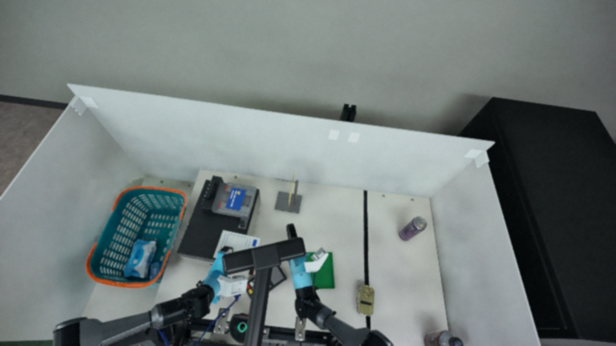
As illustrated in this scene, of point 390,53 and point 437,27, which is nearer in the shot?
point 437,27

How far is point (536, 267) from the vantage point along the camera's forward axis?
3.404 feet

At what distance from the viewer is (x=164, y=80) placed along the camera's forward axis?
194.5cm

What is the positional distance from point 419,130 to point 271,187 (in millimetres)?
1438

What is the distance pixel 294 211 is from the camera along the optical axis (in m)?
1.192

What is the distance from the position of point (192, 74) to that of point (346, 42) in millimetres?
1058

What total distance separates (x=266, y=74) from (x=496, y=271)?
162.0 centimetres

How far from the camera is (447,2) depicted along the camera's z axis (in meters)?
1.341

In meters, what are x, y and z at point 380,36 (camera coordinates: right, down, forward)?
(0.406, -0.764, 1.522)

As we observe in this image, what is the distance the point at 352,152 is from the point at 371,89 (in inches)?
38.50

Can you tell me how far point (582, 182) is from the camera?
1189 millimetres

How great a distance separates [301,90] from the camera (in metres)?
1.913

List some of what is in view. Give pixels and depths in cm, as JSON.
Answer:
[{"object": "imprinter", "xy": [216, 204], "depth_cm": 103.0}, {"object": "wet wipes pack", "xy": [139, 266], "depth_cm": 111.2}, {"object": "metal stand", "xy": [295, 203], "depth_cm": 121.1}, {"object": "teal basket", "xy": [163, 235], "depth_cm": 123.5}, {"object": "black box", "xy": [210, 224], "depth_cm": 100.3}, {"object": "purple drink can", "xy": [418, 227], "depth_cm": 105.7}]

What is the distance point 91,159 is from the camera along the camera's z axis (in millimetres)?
1004

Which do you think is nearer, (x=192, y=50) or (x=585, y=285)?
(x=585, y=285)

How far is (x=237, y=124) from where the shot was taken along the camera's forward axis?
37.82 inches

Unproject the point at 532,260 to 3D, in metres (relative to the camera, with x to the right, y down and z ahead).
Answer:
(0.871, 0.341, 1.058)

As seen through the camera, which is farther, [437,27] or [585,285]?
[437,27]
